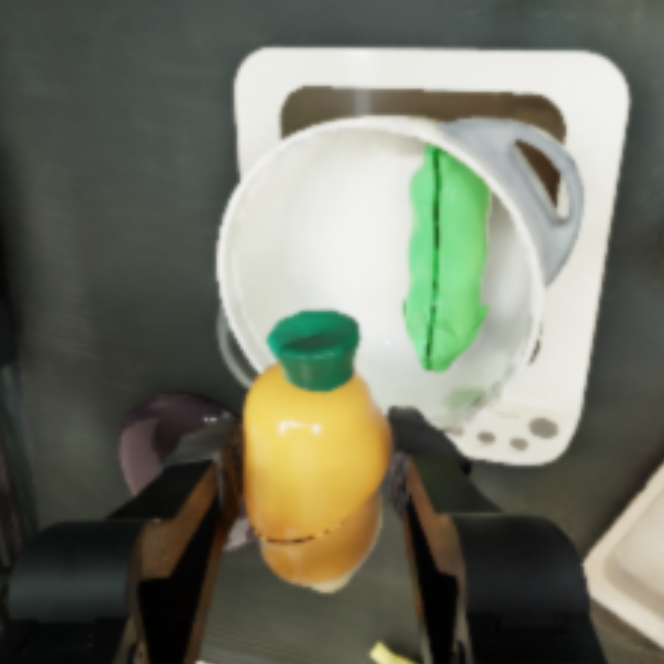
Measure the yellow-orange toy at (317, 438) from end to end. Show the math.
Physical size: about 7.0 cm
Opposite edges: (317, 311), (317, 589)
Size in pixels = 589 - 311 = 278 px
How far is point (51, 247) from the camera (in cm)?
39.8
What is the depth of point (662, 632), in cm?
33.7
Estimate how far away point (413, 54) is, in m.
0.255
